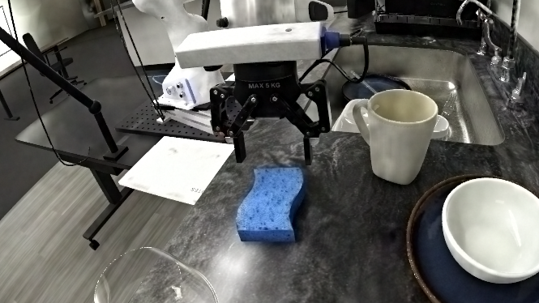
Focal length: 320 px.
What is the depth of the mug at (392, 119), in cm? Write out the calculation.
True size ≈ 12.8 cm
Edge pixels: (375, 174), (403, 89)
Size in pixels = √((403 - 375)² + (174 - 89)²) = 89 px
Distance from the camera = focal length · true size / size in pixels = 320 · 12.8 / 89 = 46.0 cm
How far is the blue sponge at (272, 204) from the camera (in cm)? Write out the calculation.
True size ≈ 7.8 cm
Edge pixels: (240, 204), (300, 204)
Size in pixels = 300 - 240 = 60 px
Distance from the camera = focal length · true size / size in pixels = 320 · 7.8 / 60 = 41.6 cm
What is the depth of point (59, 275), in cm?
134.5
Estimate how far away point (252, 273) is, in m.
0.343
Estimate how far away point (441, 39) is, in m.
0.927
